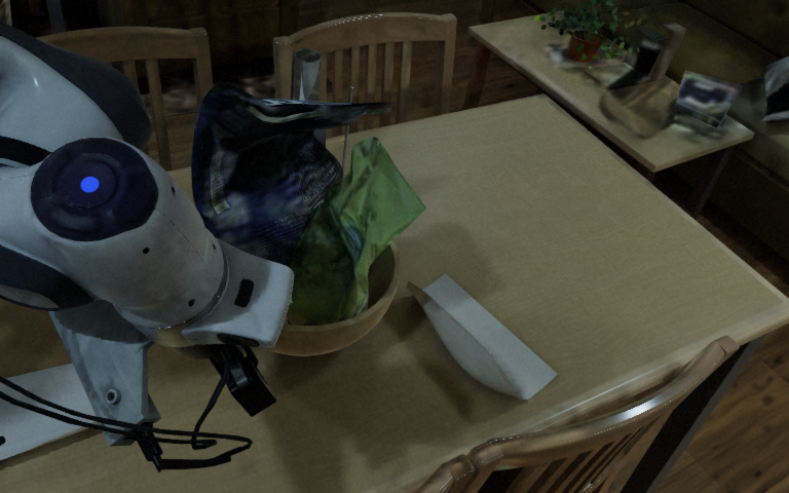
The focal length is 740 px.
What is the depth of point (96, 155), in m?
0.441
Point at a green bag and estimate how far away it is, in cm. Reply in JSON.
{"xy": [369, 192], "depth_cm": 94.4}
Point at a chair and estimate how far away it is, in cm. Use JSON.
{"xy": [345, 34], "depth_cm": 167.8}
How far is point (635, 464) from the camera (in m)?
1.947
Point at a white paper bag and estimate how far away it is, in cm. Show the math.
Position in the image: (489, 365)
Opposite edges: (409, 281), (535, 393)
Size in the image = sqrt((535 - 409)**2 + (393 - 281)**2) = 169 px
Actual size ~ 25.2 cm
Distance from the camera = focal length * actual size / size in the image = 740 * 25.2 / 169 = 110.3 cm
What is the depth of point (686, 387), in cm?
99.6
